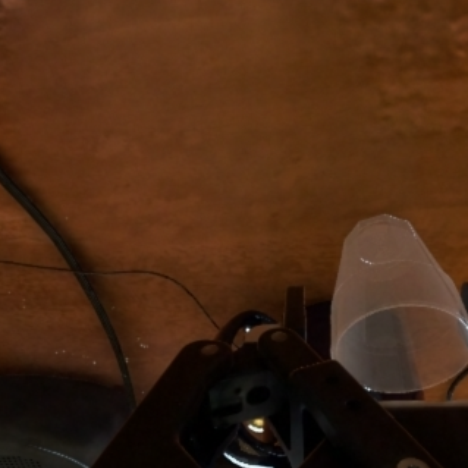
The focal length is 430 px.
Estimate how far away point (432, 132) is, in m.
0.167
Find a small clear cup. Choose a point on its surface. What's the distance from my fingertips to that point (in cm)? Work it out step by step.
Where the fingertips would meet: pixel (379, 301), depth ≈ 17.0 cm
Small clear cup: pixel (385, 304), depth ≈ 13.8 cm
Ahead = object depth - fingertip depth = 13.8 - 17.0 = -3.2 cm
Right of the fingertips ≈ -0.4 cm
Down from the fingertips ≈ -0.1 cm
Total distance = √(ahead² + right² + down²) = √((-3.2)² + (-0.4)² + (-0.1)²) = 3.2 cm
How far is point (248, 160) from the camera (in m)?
0.176
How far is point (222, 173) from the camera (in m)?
0.180
